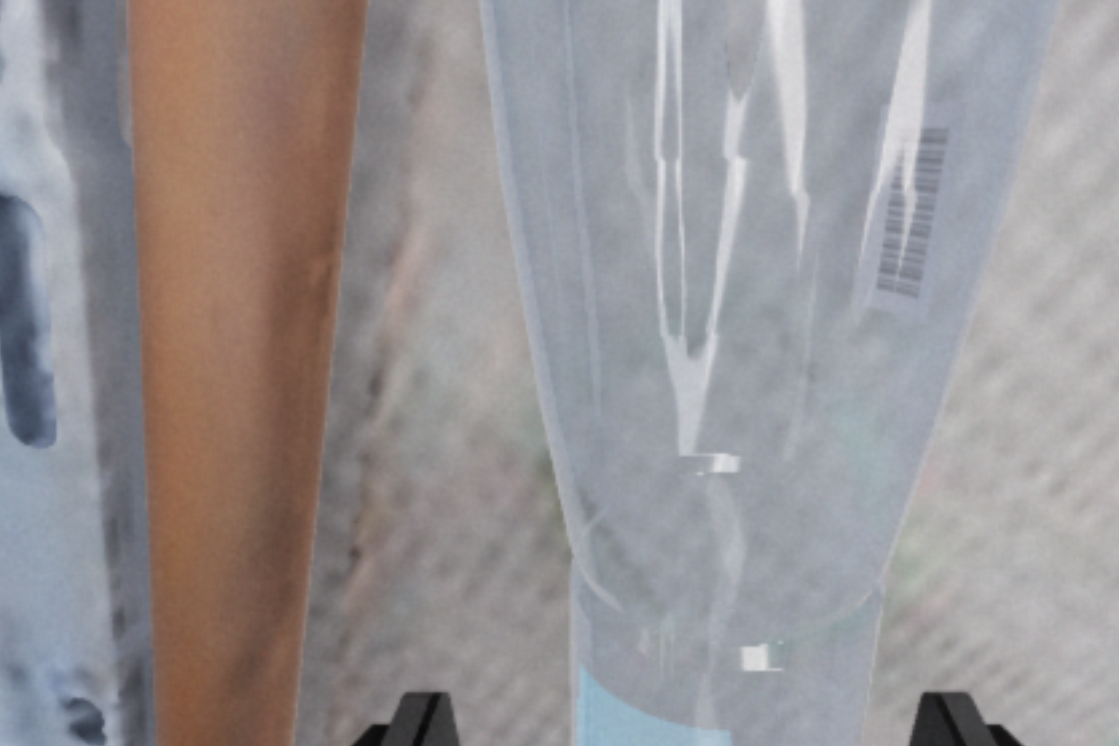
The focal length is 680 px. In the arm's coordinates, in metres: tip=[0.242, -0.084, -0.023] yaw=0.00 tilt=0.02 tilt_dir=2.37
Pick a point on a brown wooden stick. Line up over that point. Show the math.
Brown wooden stick: at (283, 95)
Spot straight below the gripper: (681, 609)
Error right in the image ~ -0.055 m
Error up in the image ~ 0.102 m
Image right, in the arm's axes = (cos(yaw), sin(yaw)) = (cos(0.00), sin(0.00)) = (1.000, 0.000)
Image up, in the arm's axes = (-sin(yaw), cos(yaw)) = (0.000, 1.000)
Move = error right * image right + error up * image up = -0.055 * (1.000, 0.000) + 0.102 * (0.000, 1.000) = (-0.055, 0.102) m
Target = tip + move = (0.242, -0.084) + (-0.055, 0.102) = (0.187, 0.018) m
Length of the move = sqrt((-0.055)**2 + 0.102**2) = 0.116 m
Lined up before the move (within 0.02 m)? 0.116 >= 0.02, so no
